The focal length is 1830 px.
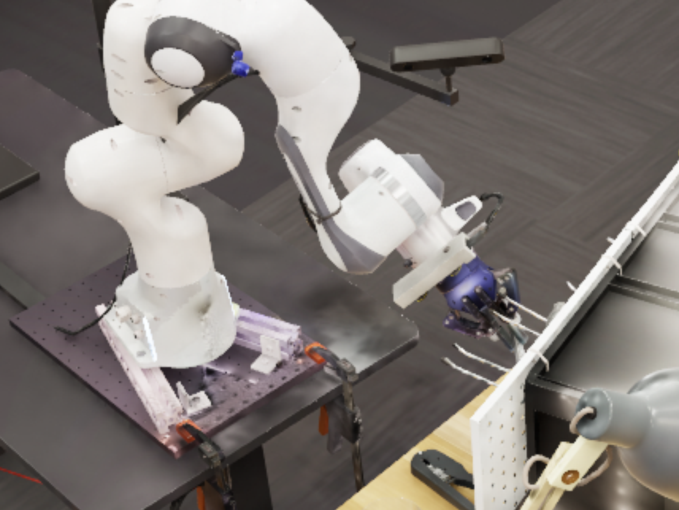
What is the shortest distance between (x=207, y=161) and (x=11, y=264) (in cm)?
66.9

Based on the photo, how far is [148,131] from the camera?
7.964 ft

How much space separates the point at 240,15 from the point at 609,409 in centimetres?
68.5

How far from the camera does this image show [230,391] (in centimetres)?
272.5

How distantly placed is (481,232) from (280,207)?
2.026 metres

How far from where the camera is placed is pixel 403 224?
96.28 inches

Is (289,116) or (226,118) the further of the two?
(226,118)

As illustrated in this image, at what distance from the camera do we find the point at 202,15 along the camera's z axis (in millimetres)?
2219

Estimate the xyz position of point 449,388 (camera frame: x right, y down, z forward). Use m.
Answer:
(0.234, 0.283, 3.879)

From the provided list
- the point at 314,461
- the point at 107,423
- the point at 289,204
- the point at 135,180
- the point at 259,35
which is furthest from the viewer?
the point at 289,204

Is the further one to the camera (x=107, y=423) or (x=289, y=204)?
(x=289, y=204)

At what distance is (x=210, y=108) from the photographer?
252.3cm

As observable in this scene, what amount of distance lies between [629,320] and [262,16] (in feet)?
1.923

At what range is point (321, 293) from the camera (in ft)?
9.596

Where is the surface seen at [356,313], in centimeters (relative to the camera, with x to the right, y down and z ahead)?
(2.6, 9.2, 287.5)

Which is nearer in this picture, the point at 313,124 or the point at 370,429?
the point at 313,124

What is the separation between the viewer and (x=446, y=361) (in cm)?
227.1

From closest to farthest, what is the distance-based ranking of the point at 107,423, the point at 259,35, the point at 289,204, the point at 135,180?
the point at 259,35 → the point at 135,180 → the point at 107,423 → the point at 289,204

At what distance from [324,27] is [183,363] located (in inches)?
25.46

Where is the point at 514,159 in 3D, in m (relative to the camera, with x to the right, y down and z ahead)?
(0.434, -0.236, 4.528)

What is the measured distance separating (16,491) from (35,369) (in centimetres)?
98.7

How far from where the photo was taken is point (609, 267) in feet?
7.725

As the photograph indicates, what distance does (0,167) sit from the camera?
10.718 ft
